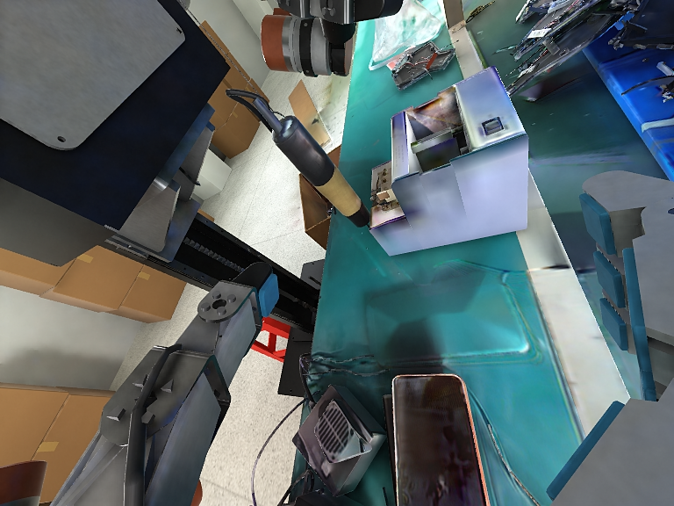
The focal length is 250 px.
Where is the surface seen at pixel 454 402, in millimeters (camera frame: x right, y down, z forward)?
(114, 146, 241)

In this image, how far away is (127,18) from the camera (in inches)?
9.91

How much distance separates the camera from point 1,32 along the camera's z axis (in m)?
0.176

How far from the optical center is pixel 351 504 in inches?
10.25

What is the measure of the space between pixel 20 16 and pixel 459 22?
83.5cm

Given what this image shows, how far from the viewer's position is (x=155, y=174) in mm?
249

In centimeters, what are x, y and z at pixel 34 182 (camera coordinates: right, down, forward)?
(-21.8, -5.1, 17.8)

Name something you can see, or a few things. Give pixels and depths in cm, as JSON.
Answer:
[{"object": "black power supply", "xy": [344, 424], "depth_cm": 26.4}, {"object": "pale stepped machine", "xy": [417, 206], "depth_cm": 29.7}, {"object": "phone", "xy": [451, 442], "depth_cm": 22.6}]

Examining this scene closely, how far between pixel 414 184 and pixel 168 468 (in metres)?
0.274

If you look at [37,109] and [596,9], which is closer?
[37,109]

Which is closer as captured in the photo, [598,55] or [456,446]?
[456,446]

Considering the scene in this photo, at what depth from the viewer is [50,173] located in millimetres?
186

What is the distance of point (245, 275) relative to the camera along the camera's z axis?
5.61 inches

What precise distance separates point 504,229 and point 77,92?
1.496 ft

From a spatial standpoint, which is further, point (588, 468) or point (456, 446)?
point (456, 446)

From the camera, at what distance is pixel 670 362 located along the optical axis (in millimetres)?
64

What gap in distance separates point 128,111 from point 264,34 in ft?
0.798

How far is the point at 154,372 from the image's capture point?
0.268ft
